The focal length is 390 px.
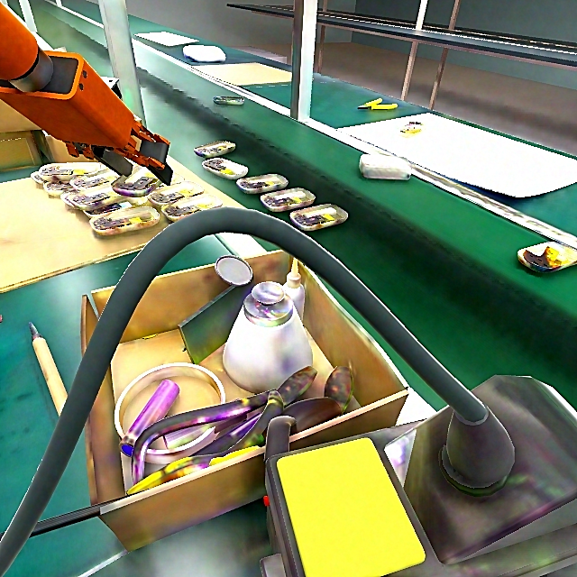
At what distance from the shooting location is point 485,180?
73.3 centimetres

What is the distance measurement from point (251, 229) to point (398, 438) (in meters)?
0.154

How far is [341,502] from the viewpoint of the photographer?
0.167 metres

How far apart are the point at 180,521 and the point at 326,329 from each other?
0.185 metres

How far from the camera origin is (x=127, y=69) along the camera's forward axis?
75.2cm

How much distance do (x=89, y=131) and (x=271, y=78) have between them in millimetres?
1201

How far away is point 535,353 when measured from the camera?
40.0cm

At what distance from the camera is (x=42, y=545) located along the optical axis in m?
0.242

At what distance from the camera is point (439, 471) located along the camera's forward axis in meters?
0.170

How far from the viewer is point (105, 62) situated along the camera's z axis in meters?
1.526

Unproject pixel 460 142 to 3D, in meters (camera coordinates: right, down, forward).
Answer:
(0.404, -0.343, 0.923)

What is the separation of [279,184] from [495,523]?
0.589m

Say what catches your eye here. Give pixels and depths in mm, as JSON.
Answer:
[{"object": "white dispenser bottle", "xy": [267, 355], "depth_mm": 318}, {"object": "white sheet", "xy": [453, 146], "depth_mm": 900}, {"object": "white casing", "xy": [382, 167], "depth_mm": 723}, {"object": "small oval container", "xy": [563, 255], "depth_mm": 549}]

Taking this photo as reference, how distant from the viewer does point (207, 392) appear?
13.13 inches

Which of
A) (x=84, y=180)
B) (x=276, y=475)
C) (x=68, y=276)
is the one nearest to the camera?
(x=276, y=475)

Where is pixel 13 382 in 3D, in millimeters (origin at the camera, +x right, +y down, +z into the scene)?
(-236, 81, 336)

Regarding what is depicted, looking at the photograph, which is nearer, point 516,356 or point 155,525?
point 155,525
